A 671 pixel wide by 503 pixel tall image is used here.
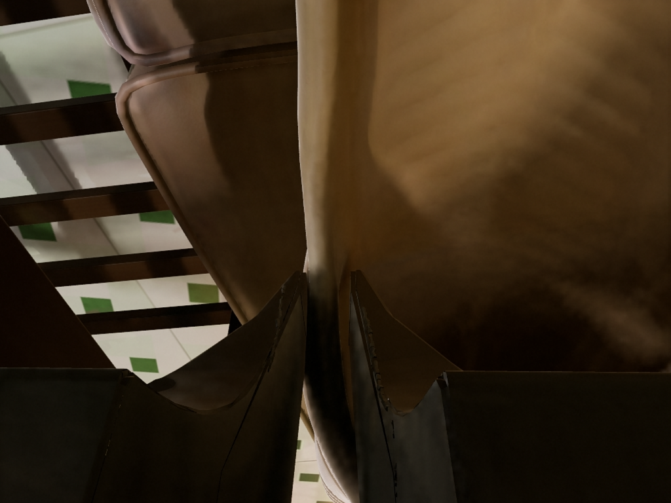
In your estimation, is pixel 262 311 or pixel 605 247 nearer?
pixel 262 311

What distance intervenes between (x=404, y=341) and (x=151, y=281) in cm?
72.2

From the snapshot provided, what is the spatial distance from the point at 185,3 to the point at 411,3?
0.083 metres

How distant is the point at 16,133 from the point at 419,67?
0.413 m

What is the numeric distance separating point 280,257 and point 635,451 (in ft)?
0.694

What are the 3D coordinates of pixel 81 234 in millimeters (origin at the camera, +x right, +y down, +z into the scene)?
(-304, -21, 712)

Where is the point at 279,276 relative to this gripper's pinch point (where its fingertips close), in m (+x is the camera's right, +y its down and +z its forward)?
(-0.021, 0.007, 0.104)

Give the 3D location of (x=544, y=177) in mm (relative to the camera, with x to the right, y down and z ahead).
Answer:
(49, -17, 139)

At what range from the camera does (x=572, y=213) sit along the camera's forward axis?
0.478 feet

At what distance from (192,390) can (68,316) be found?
0.101m

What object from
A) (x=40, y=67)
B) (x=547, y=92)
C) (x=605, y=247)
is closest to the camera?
(x=547, y=92)

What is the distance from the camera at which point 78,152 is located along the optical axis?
0.624m

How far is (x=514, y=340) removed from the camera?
19.0cm

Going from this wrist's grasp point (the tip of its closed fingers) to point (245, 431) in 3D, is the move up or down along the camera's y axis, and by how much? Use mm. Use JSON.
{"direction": "down", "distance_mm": 19}

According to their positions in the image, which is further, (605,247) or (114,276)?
(114,276)

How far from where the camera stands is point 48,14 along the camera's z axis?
37.7 cm

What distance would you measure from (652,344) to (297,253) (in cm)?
13.0

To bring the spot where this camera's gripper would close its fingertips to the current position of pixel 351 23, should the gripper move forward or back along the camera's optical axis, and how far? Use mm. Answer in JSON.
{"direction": "back", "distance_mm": 37}

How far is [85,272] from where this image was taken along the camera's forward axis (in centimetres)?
55.6

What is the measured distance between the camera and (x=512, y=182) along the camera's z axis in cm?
14.2

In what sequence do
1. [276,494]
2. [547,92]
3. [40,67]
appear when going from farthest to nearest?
[40,67], [547,92], [276,494]

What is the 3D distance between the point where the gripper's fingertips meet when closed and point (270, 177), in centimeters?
7.4

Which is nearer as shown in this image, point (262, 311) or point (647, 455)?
point (647, 455)

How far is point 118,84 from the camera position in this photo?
565mm

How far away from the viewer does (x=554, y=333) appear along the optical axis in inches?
7.20

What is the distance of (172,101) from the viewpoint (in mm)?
192

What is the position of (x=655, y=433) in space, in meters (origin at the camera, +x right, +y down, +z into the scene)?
(0.017, 0.010, 0.032)
